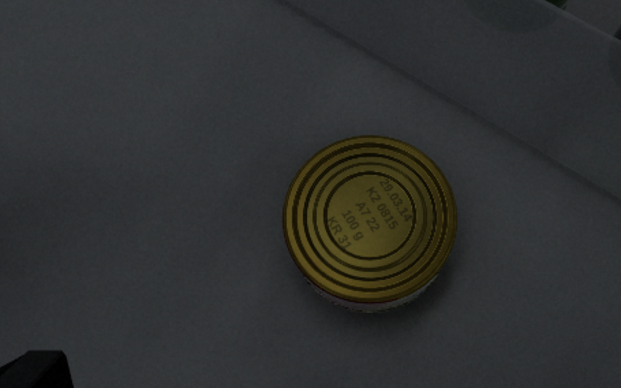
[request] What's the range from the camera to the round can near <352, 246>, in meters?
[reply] 0.196
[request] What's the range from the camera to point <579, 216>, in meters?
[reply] 0.220
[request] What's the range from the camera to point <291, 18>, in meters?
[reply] 0.278
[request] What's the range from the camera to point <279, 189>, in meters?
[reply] 0.244
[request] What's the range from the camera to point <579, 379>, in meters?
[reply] 0.197
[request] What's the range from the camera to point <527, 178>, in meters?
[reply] 0.230
